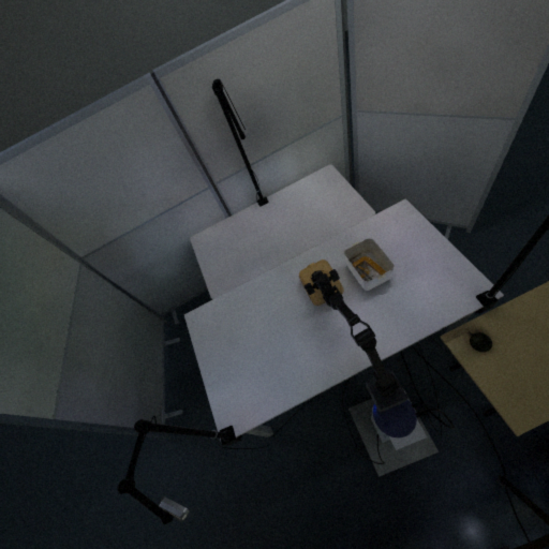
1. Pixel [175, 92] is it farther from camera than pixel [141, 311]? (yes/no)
No
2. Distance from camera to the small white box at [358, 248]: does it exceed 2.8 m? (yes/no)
No
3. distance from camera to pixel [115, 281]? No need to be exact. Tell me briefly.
The camera is 2.3 m from pixel [115, 281].
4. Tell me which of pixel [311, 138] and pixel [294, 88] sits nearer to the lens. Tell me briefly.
Closer: pixel [294, 88]
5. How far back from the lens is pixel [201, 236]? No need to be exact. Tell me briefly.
The depth is 2.3 m.
